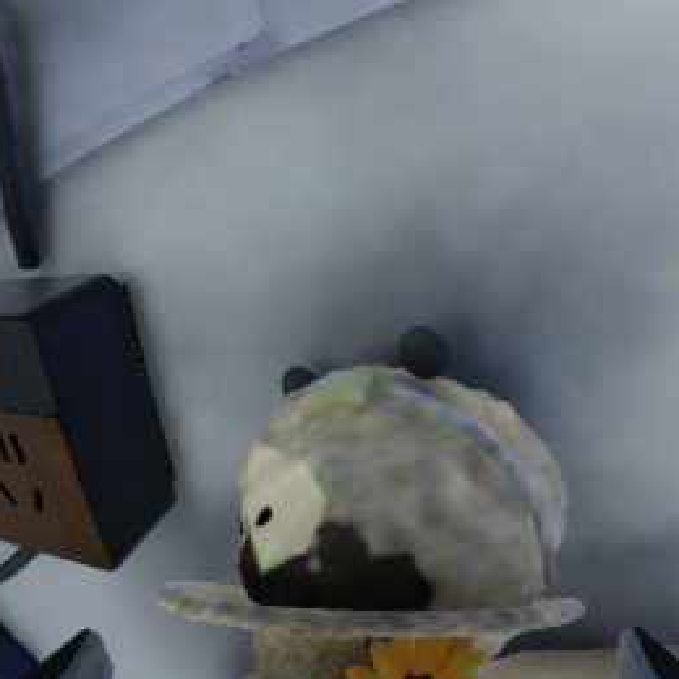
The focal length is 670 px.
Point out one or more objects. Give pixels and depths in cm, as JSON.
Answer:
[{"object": "plush toy", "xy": [463, 500], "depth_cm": 9.5}, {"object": "rectangular box", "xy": [19, 447], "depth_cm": 15.0}]

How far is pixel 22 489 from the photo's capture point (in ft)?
0.506

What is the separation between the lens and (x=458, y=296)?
13.3 centimetres

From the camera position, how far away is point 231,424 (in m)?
0.169

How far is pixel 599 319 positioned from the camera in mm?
124

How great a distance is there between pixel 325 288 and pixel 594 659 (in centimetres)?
11.4

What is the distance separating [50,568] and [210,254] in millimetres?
157

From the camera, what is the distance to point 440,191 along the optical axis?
0.127 m

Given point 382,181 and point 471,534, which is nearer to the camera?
point 471,534

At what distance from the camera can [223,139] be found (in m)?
0.139

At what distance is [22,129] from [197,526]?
12.0 cm

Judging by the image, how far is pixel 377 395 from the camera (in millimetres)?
111

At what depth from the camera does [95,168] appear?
155 millimetres

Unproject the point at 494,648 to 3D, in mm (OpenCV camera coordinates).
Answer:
(23, 47, 92)

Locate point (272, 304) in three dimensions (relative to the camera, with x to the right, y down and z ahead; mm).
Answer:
(-15, -8, 150)

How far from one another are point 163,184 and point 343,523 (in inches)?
3.65
